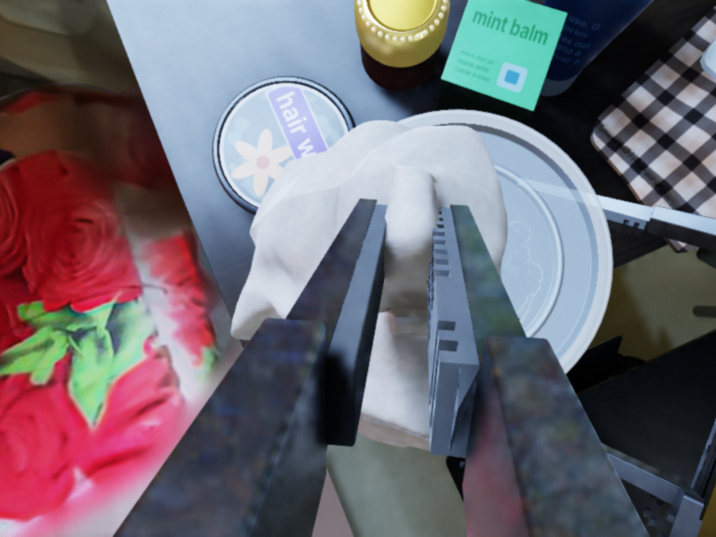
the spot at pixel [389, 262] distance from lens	3 inches.
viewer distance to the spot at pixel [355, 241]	3 inches.
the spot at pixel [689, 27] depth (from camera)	11 inches.
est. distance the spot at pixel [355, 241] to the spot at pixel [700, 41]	12 inches.
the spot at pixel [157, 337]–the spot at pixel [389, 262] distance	21 inches.
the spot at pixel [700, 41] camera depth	11 inches.
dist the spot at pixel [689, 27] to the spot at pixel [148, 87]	14 inches.
